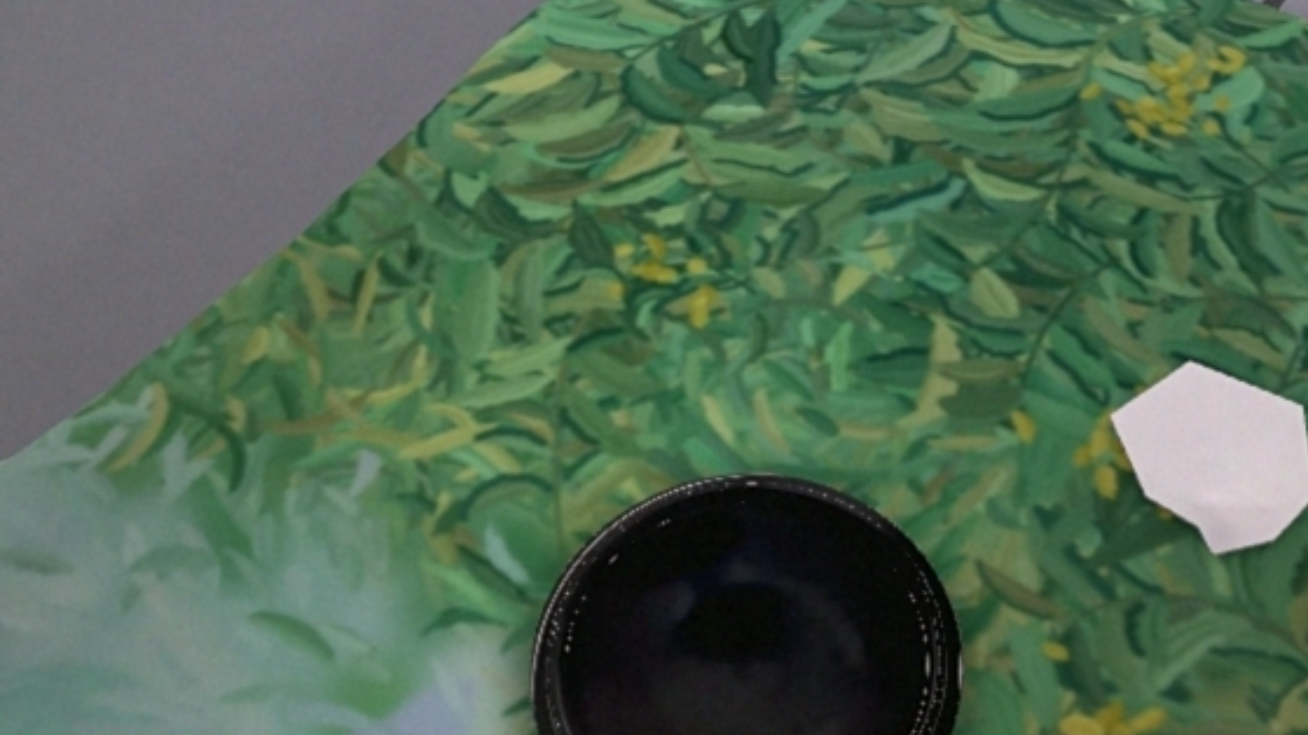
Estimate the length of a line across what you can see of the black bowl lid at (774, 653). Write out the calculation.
True size ≈ 13.0 cm
Endpoints: (531, 653), (963, 653)
Apparent size = 963 − 531 = 432 px
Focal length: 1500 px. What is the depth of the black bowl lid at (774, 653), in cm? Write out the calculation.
Distance from the camera = focal length × true size / apparent size = 1500 × 13.0 / 432 = 45.1 cm
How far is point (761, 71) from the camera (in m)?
0.643
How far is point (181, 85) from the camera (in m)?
1.798
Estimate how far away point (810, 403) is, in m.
0.526
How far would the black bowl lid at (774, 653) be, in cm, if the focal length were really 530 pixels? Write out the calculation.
Distance from the camera = focal length × true size / apparent size = 530 × 13.0 / 432 = 15.9 cm
